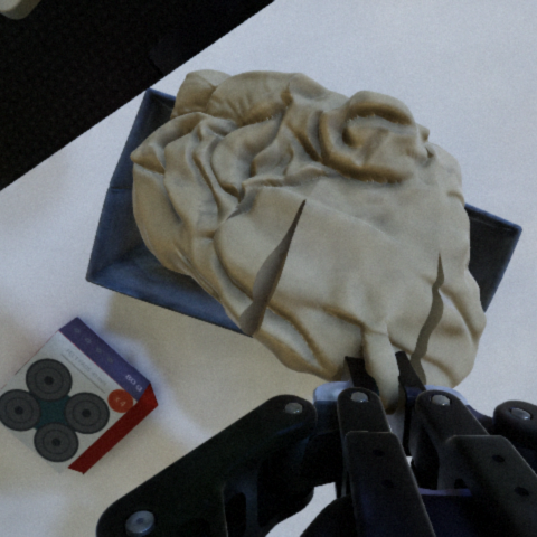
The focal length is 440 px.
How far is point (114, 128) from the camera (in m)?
0.428
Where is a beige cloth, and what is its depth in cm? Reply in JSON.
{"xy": [308, 276], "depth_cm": 15.5}
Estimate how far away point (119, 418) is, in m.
0.451
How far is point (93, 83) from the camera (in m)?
1.173
